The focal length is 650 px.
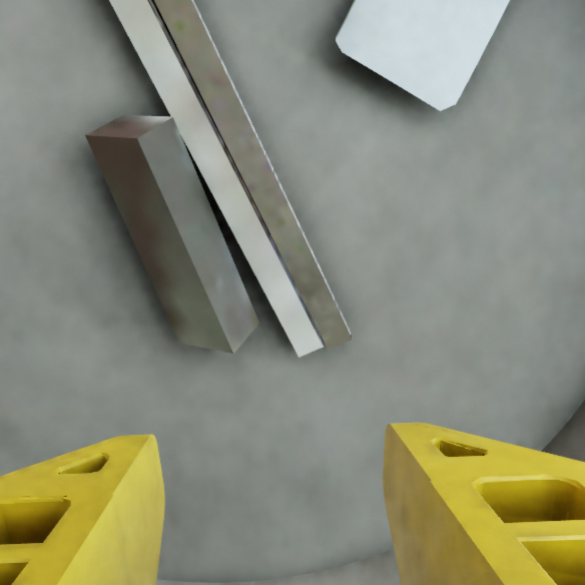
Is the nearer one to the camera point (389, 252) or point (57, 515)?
point (57, 515)

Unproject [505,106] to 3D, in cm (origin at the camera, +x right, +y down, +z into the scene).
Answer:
(5.0, -4.4, 15.5)

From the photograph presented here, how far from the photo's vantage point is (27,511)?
0.233ft

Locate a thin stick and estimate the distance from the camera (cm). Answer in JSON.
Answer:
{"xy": [309, 270], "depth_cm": 16.2}

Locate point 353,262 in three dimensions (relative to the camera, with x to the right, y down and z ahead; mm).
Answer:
(16, -8, 169)

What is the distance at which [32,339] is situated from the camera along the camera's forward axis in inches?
6.71

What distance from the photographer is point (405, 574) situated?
88mm

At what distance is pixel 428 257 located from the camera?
0.559ft

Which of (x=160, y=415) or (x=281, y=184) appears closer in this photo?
(x=281, y=184)

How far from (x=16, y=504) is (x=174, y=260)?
0.271 ft

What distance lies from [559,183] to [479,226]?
22mm

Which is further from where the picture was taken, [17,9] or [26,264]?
[26,264]

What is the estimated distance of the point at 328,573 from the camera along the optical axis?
0.707 ft

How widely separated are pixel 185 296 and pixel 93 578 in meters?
0.093

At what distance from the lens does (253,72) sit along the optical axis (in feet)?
0.480

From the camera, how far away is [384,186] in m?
0.161

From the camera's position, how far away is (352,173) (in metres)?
0.159

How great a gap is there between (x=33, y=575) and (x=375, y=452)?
15.1cm
